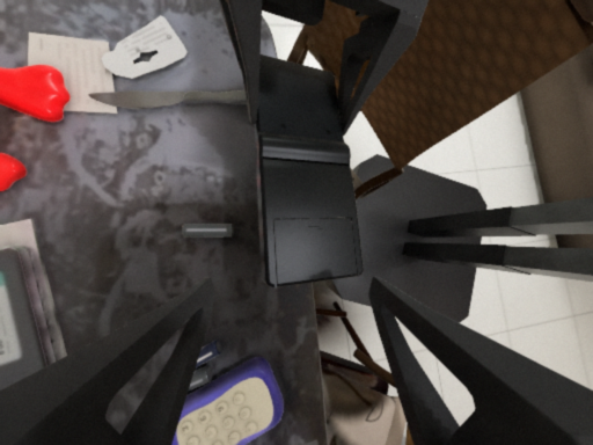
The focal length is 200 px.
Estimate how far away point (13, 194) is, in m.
0.20
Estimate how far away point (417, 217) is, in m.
0.82
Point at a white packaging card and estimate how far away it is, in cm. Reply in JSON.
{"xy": [144, 39], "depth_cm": 21.6}
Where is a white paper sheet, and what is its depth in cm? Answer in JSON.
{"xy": [79, 71], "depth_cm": 21.0}
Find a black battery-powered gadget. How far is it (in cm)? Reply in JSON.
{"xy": [292, 146], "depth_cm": 14.4}
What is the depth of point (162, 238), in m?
0.21
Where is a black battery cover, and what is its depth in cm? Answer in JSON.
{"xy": [297, 247], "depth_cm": 13.4}
